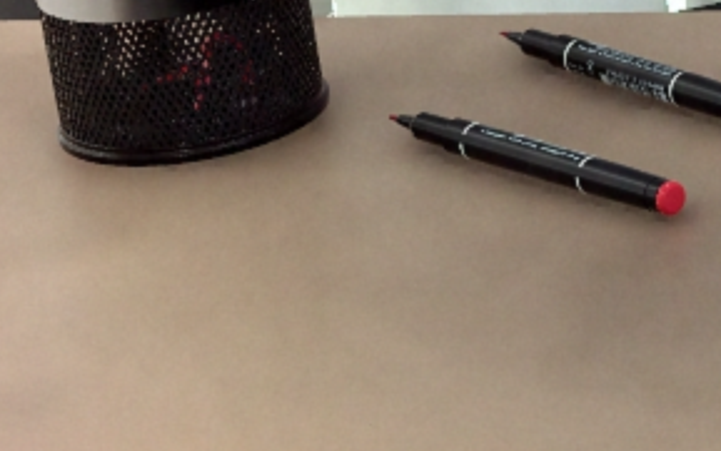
Input: What's the camera's distance to pixel (195, 297)? Use centimetres.
Output: ~108.2 cm
Input: What depth would a depth sensor at the camera report for the marker near (490, 145)? Use centimetres.
Output: ~113.3 cm
Input: Pixel (652, 58) or pixel (21, 404): which one is nearer the camera?
Output: Pixel (21, 404)
Input: Please estimate how far pixel (375, 75) lies from the marker near (490, 145). Use centimetres.
Output: ~10.7 cm
Input: How far is pixel (565, 150) from me, looking through this camera? Use centimetres.
Output: ~111.3 cm
Input: Checking: how far is pixel (63, 168) from my camera right now? Use centimetres.
Output: ~119.7 cm
Input: camera to pixel (415, 23) distance pls
Use centimetres.
Output: ~127.5 cm
Input: What depth would a depth sensor at the camera report for pixel (375, 75)? Use centimetres.
Output: ~123.3 cm
